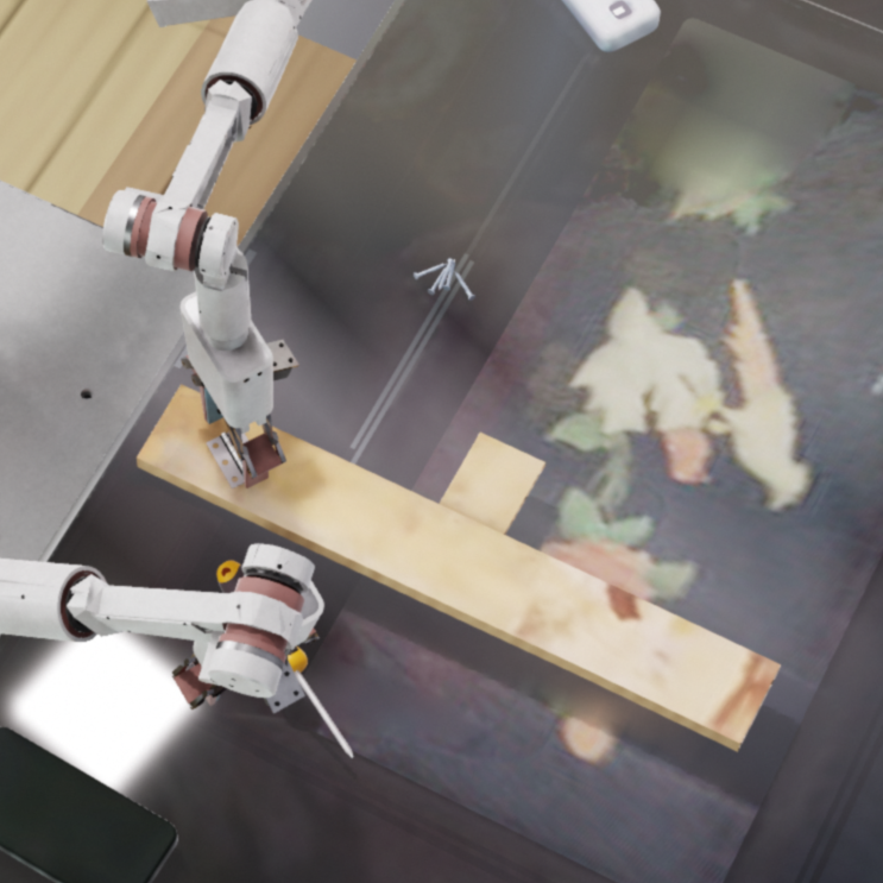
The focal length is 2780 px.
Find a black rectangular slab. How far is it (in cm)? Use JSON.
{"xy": [4, 786], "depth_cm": 219.8}
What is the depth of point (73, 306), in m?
2.933
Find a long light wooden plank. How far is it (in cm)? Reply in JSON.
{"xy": [409, 553], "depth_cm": 228.9}
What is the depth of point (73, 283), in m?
2.947
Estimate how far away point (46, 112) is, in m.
3.537
